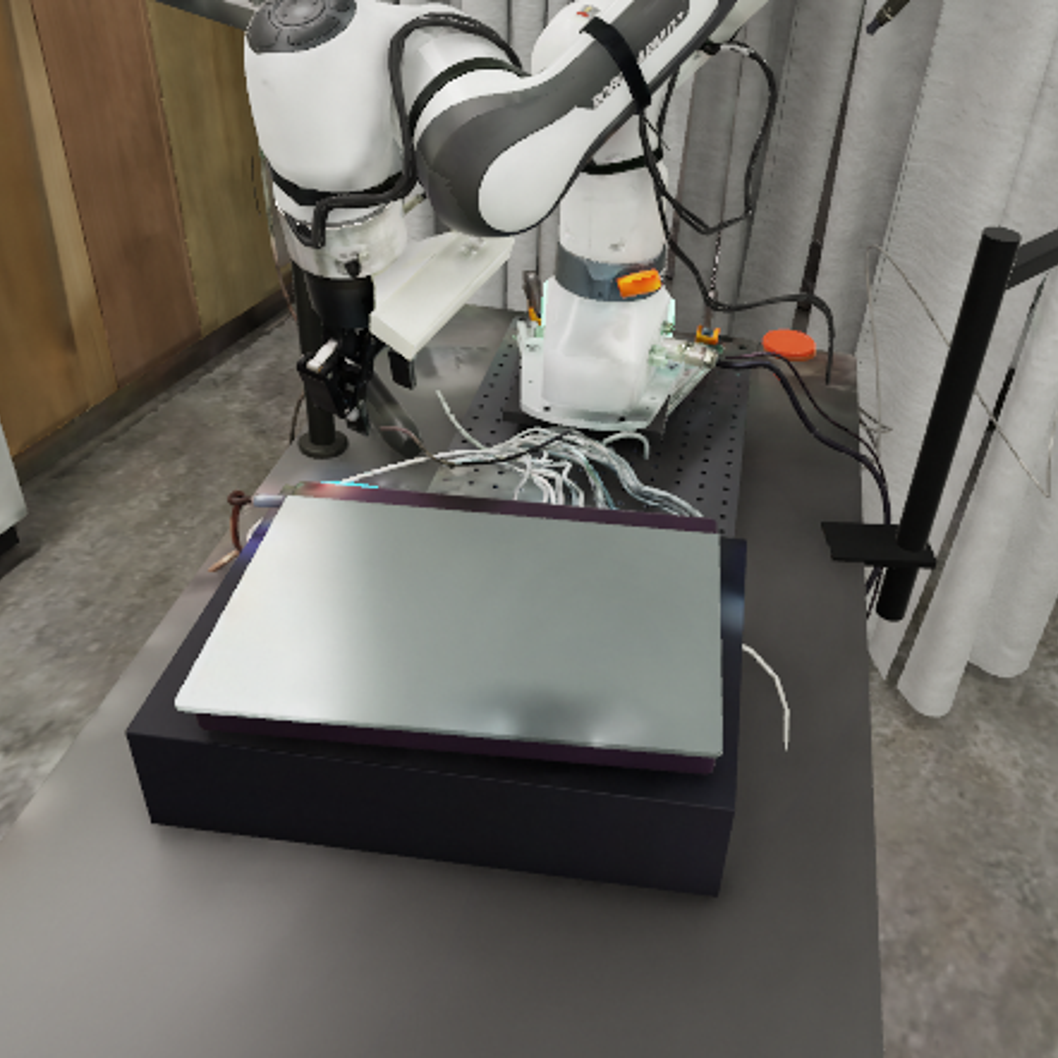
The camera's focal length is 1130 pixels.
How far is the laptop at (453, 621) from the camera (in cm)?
77.6
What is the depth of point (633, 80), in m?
0.729
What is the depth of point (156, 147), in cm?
250.4
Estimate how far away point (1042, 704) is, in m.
2.216
